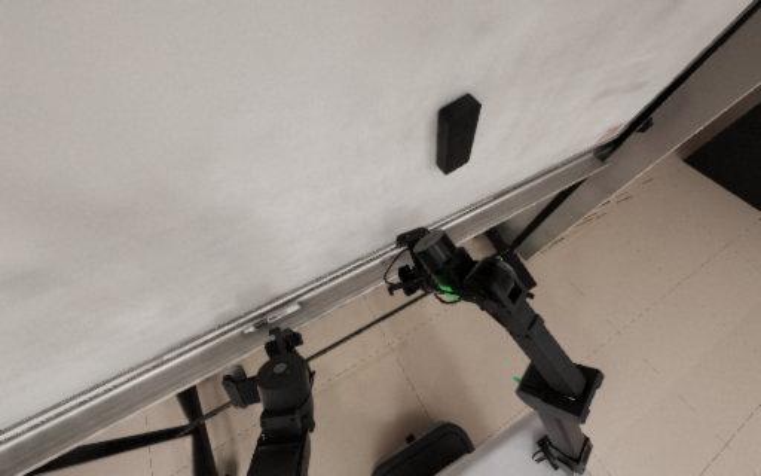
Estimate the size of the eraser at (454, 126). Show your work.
Real size ≈ 12.4 cm
Edges: (444, 175), (462, 93)
Size in the image = √((462 - 444)² + (175 - 93)²) = 84 px
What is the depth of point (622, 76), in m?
0.550
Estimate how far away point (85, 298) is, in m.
0.310
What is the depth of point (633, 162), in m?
1.040
